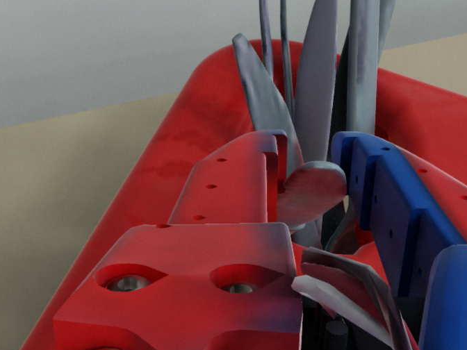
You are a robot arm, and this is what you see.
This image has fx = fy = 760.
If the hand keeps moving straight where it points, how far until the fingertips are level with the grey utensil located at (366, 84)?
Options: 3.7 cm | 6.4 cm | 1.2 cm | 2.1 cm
6.4 cm
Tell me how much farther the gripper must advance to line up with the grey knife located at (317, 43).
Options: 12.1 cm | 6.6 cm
6.6 cm
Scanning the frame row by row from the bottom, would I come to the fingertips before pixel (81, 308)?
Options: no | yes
no
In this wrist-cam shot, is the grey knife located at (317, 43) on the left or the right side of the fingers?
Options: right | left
right
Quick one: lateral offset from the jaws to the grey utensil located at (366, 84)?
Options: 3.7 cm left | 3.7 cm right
3.7 cm right
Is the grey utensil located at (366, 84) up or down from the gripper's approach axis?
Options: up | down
down
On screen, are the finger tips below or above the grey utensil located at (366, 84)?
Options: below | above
below
